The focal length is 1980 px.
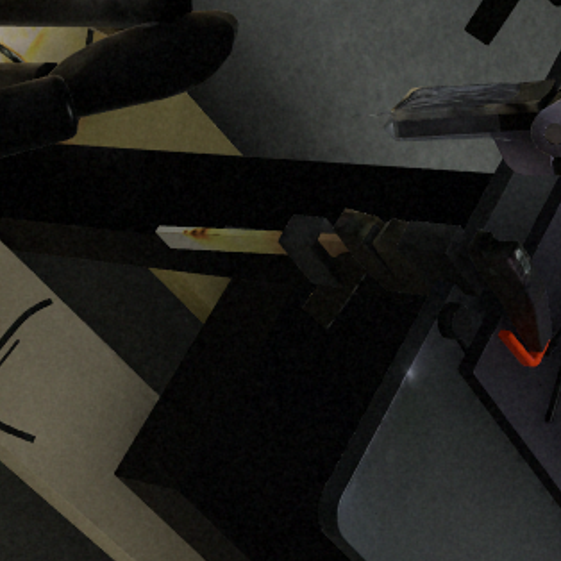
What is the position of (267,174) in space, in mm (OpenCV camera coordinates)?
(-10, -82, 1525)

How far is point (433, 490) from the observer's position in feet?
4.004

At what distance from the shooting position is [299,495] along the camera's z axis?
1898 millimetres

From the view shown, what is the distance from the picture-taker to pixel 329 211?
145.5cm

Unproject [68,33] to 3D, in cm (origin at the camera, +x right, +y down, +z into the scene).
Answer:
(-18.7, -21.9, 176.0)

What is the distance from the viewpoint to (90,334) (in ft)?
5.942

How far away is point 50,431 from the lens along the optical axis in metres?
1.789

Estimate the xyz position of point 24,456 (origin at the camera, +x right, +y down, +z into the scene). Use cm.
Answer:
(-22.5, 15.5, 177.0)

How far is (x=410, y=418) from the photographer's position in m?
1.198

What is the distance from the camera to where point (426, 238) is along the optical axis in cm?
120.8

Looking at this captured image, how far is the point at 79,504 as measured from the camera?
182.1 cm

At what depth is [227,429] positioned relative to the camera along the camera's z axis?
5.977 feet
